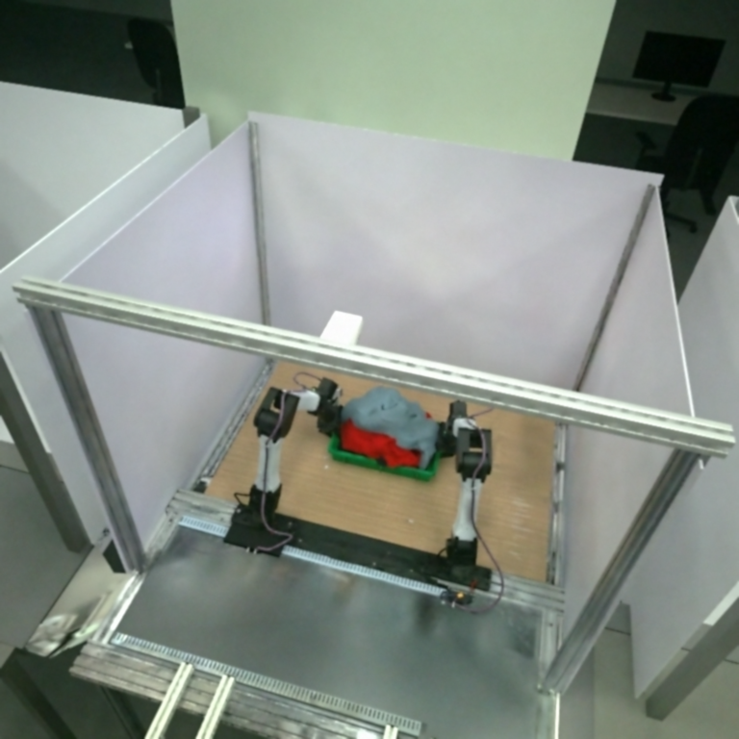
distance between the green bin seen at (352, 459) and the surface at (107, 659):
0.92m
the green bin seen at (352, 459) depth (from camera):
2.13m
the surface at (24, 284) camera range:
1.16m
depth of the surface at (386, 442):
2.04m
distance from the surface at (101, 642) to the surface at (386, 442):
0.98m
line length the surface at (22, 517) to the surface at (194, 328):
1.24m
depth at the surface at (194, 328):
1.10m
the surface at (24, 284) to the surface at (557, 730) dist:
1.59m
